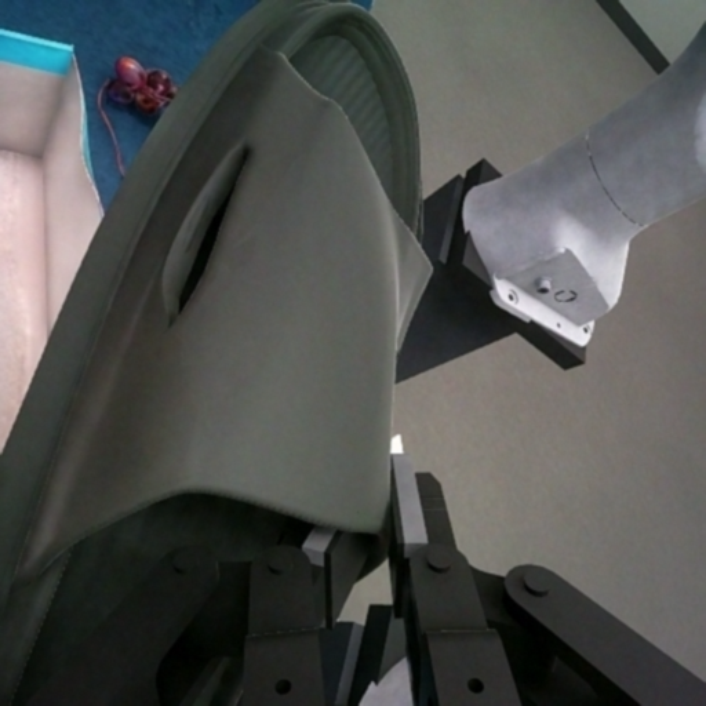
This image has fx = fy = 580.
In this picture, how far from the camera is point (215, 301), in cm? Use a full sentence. The z-distance from the camera to point (215, 301) is 11.8 cm.
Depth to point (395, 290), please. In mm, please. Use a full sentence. The depth of point (395, 290) is 151 mm.
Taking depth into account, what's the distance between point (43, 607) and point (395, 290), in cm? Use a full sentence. The direct distance between point (43, 607) and point (395, 290) works out to 10.5 cm.
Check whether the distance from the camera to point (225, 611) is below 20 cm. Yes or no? yes
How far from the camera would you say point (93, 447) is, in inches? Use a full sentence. From where the picture was taken, point (93, 447) is about 4.4 in away.
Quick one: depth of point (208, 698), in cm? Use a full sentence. The camera is separated from point (208, 698) by 17.8 cm.
